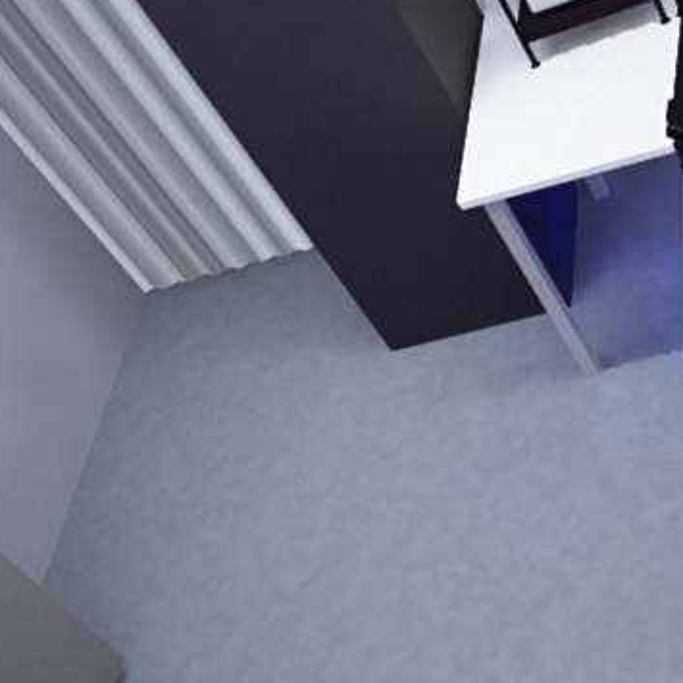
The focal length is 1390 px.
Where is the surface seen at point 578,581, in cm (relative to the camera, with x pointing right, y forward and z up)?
(58.6, 343.5, -59.5)

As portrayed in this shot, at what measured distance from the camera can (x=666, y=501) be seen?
345.6 cm

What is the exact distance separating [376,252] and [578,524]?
101.4cm

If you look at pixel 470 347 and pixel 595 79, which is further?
pixel 470 347

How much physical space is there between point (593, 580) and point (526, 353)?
853mm

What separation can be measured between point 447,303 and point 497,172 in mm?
816

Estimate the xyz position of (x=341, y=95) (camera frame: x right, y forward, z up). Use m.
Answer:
(0.000, 3.634, 0.645)

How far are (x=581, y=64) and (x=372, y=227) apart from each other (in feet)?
2.611

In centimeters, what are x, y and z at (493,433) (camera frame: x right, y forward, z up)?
(42.8, 391.2, -26.0)

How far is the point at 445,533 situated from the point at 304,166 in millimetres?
1074

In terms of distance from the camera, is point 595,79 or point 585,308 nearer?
point 595,79

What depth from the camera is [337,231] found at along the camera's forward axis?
4.009m

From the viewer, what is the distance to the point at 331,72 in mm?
3582

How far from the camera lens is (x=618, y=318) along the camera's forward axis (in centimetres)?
396.1

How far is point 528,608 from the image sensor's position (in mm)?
3459

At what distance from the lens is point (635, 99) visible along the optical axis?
331.9cm

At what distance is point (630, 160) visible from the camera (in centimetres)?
319.9

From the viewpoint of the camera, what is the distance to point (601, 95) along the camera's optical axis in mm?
3399

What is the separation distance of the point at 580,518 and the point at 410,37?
51.12 inches

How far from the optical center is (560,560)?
3.504 meters
